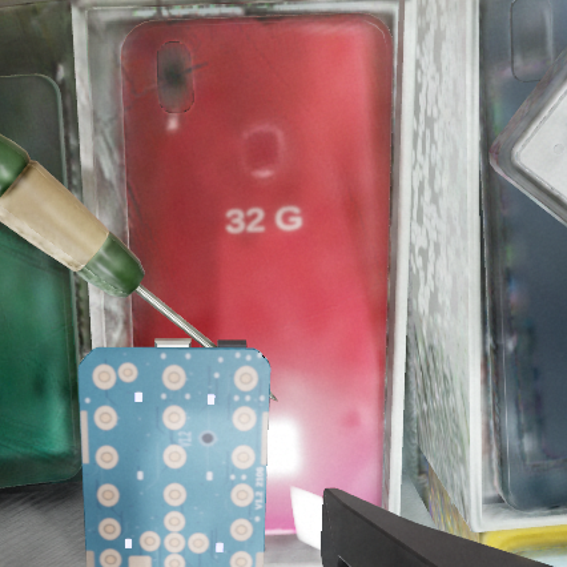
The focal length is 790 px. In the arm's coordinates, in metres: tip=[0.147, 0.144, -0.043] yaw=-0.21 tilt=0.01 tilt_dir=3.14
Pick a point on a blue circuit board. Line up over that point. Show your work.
Blue circuit board: at (153, 479)
Spot straight below the gripper: (160, 472)
Gap right in the picture ≈ -0.002 m
Gap up in the picture ≈ -0.001 m
Picture right, in the arm's axes = (cos(yaw), sin(yaw)) = (cos(-0.21), sin(-0.21)) = (0.978, -0.208)
Picture up, in the arm's axes = (-sin(yaw), cos(yaw)) = (0.208, 0.978)
Move = gap right × picture right + gap up × picture up = -0.002 × (0.978, -0.208) + (-0.001) × (0.208, 0.978) = (-0.002, -0.001) m
New position = tip + move = (0.147, 0.144) + (-0.002, -0.001) = (0.145, 0.143) m
Length of the move = √((-0.002)² + (-0.001)²) = 0.002 m
Lined up before moving (within 0.02 m)? 0.002 < 0.02, so yes
